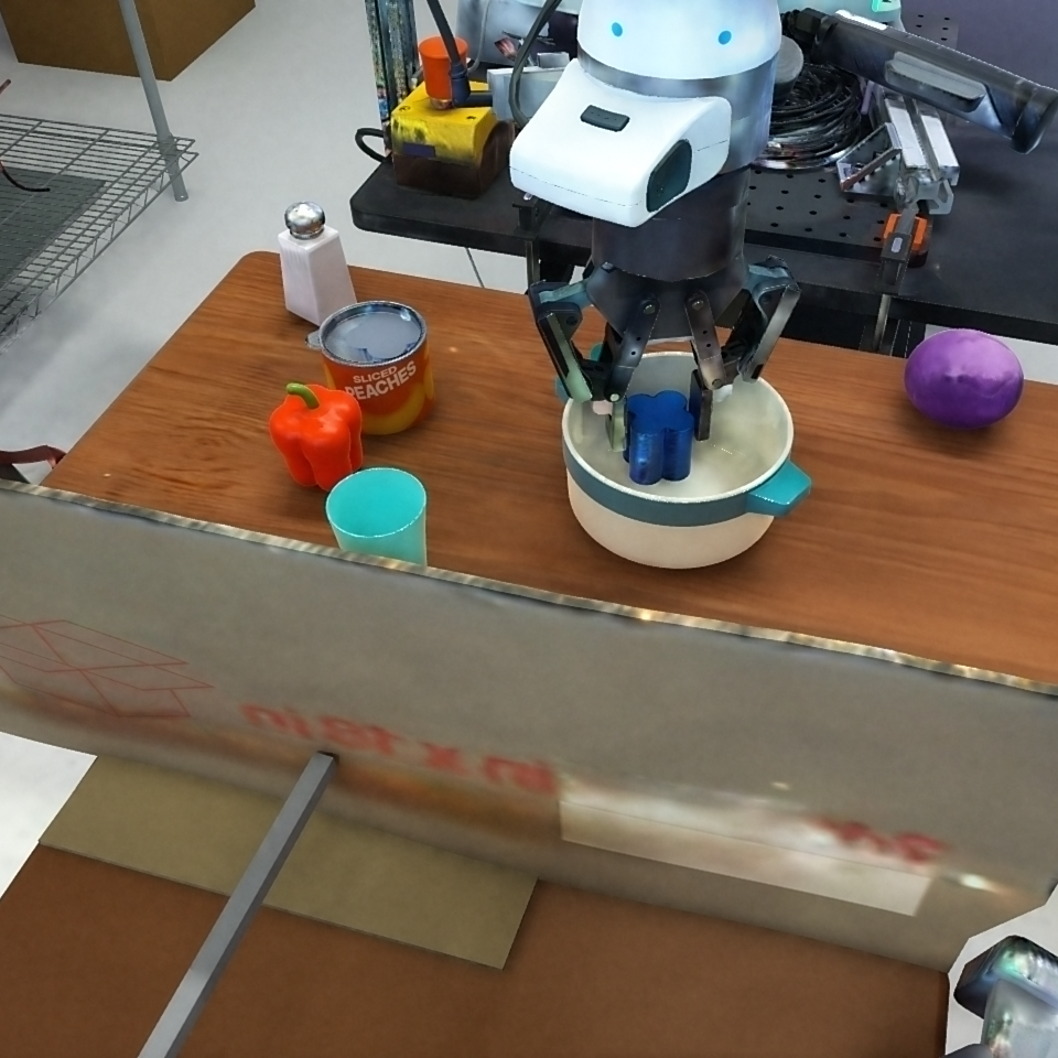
In the real world, how wide is the purple ovoid?
approximately 0.069 m

Please report the distance between the lens and the purple ovoid.
approximately 0.669 m

i need the depth for the cardboard panel
approximately 0.504 m

